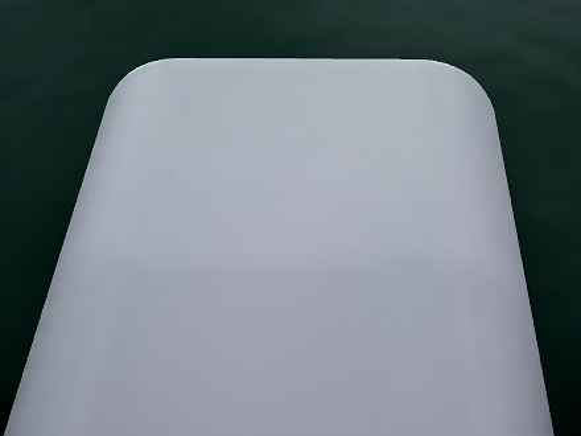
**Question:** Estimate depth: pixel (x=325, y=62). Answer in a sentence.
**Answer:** Relative to the camera, pixel (x=325, y=62) sits at a depth of 87 mm.

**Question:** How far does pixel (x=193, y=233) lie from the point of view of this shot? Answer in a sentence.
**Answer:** The distance between the camera and pixel (x=193, y=233) comes out to 71 mm.

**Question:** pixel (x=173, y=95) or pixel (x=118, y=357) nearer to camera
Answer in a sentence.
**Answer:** Between pixel (x=173, y=95) and pixel (x=118, y=357), the one closer to the camera is pixel (x=118, y=357).

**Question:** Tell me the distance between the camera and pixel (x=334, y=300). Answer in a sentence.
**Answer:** The camera sees pixel (x=334, y=300) at a depth of 66 mm.

